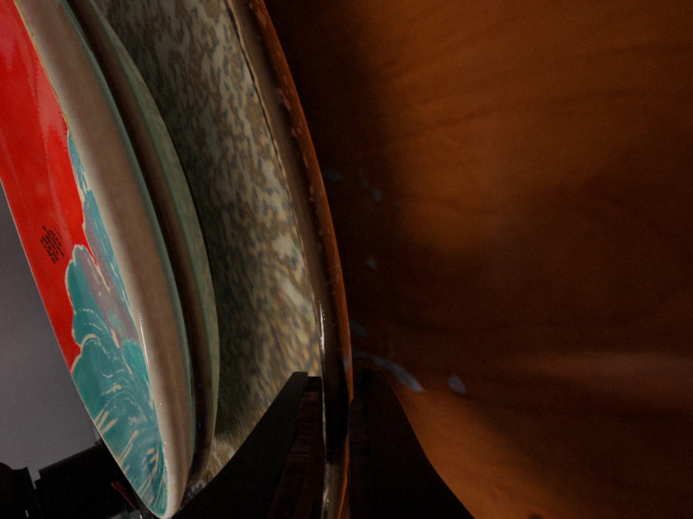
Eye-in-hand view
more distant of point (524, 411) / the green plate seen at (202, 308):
The green plate seen at (202, 308)
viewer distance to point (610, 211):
2.6 inches
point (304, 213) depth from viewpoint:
3.3 inches
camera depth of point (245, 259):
5.6 inches
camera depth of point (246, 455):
2.6 inches
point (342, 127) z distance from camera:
4.2 inches
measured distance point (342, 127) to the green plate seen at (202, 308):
2.2 inches
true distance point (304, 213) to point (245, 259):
2.5 inches
